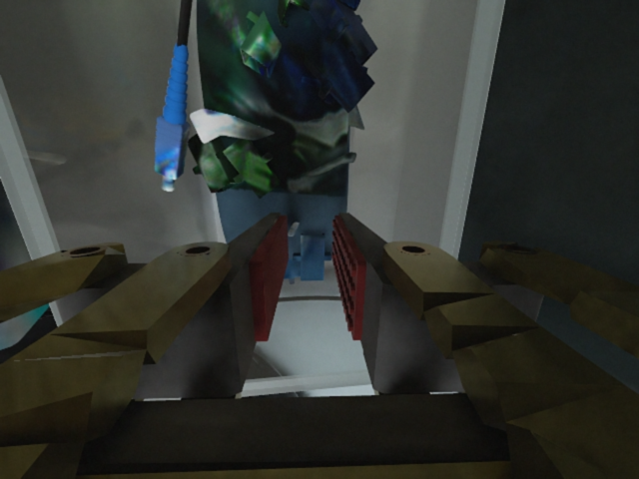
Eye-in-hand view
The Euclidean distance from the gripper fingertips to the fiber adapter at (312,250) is 0.019 m.
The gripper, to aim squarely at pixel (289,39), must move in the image up.
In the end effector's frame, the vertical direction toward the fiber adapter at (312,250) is down.
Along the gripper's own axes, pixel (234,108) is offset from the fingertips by 0.035 m to the left, 0.057 m up and 0.022 m forward.
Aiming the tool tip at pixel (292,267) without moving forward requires 0.011 m to the left and 0.025 m down.
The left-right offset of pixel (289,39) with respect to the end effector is 0.007 m to the left.
